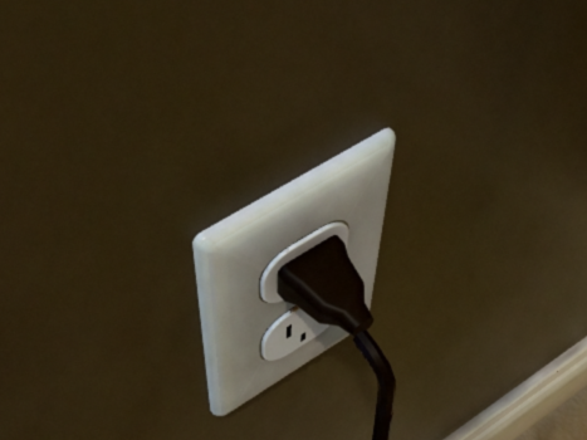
From the look of it, the wall socket located at 243,257 is 0.31 m from the camera.
The distance of the spot at pixel 287,370 from the wall socket located at 243,257 is about 0.09 m.
The direct distance between the spot at pixel 169,399 and the spot at pixel 534,121 works out to 0.16 m.
